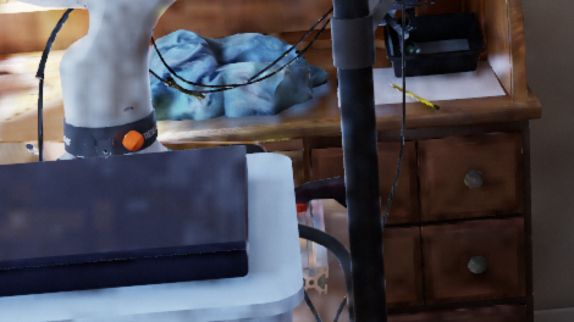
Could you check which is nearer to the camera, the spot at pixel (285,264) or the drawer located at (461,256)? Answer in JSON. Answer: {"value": "spot at pixel (285,264)"}
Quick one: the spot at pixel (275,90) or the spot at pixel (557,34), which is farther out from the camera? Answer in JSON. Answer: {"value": "spot at pixel (557,34)"}
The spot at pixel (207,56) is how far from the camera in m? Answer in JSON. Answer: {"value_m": 2.32}
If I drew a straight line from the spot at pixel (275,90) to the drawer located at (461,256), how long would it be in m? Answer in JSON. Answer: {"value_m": 0.42}
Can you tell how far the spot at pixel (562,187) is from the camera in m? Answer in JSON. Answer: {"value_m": 2.95}
